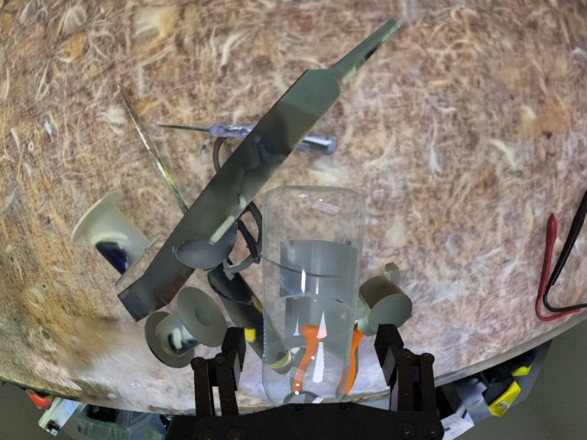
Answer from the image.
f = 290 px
Which sits closer to the camera, the clear container at pixel (329, 240) or the solder reel at pixel (165, 328), in this frame?
Answer: the clear container
Which sits closer to the camera, the pale grey spool at pixel (122, 241) or the spot at pixel (212, 311), in this frame?
Answer: the pale grey spool at pixel (122, 241)
Which sits closer to the camera, the spot at pixel (211, 195) or the spot at pixel (382, 357), in this frame?
Answer: the spot at pixel (382, 357)
Which sits closer to the camera, the spot at pixel (499, 391) or the grey flat file at pixel (164, 275), in this frame?
Answer: the grey flat file at pixel (164, 275)
